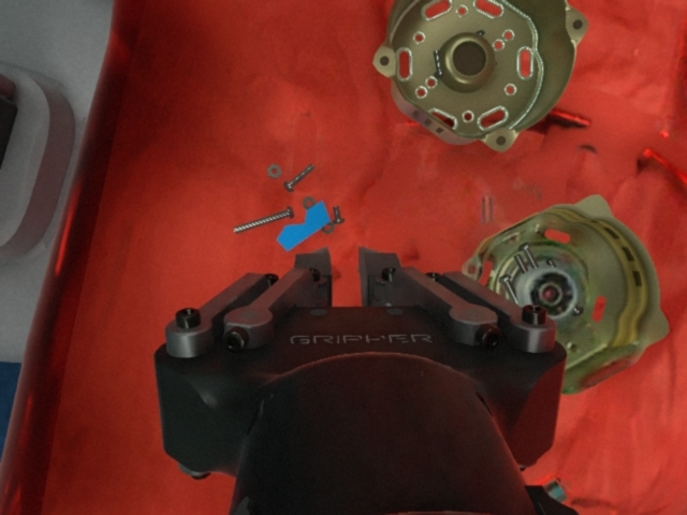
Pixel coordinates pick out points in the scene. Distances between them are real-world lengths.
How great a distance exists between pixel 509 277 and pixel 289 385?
0.184m

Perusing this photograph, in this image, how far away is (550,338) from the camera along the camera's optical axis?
120 mm

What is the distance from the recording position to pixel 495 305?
132 millimetres

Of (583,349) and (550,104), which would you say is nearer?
(550,104)

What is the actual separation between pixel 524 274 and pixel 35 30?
30.22 inches

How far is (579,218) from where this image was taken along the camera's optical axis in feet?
0.807

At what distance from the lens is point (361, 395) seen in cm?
8.2

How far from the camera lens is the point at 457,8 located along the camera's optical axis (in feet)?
0.848

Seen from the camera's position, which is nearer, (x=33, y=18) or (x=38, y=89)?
(x=38, y=89)

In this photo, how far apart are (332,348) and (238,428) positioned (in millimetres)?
29

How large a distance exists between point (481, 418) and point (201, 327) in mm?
62

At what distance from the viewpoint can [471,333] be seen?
123 mm

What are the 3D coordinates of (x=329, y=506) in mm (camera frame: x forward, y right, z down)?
(62, -2, 29)

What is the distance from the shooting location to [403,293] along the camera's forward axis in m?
0.155

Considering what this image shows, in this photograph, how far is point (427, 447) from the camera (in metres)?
0.071

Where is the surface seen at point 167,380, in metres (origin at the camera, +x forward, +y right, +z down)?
(0.116, -0.037, 0.026)

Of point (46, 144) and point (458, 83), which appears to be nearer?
point (458, 83)
